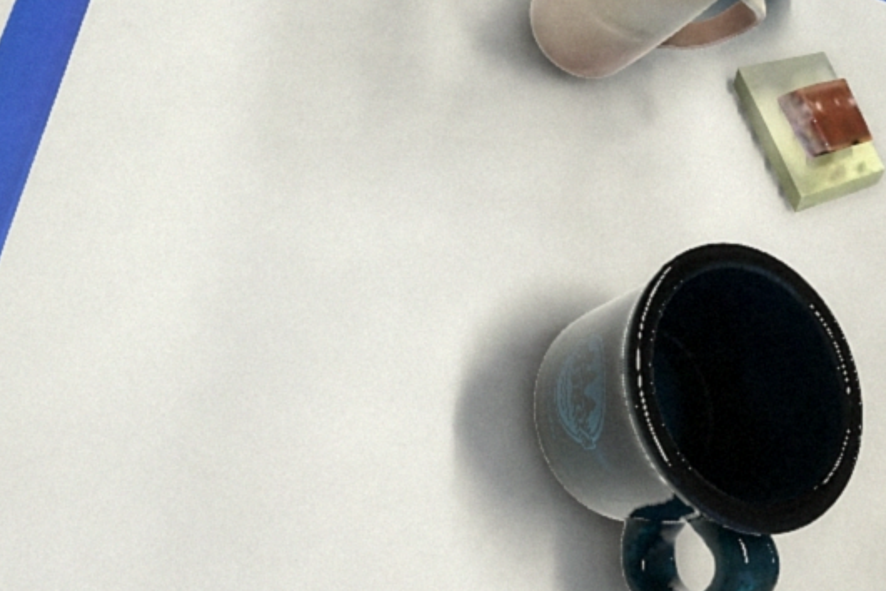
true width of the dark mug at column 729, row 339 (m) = 0.120
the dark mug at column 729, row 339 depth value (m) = 0.337
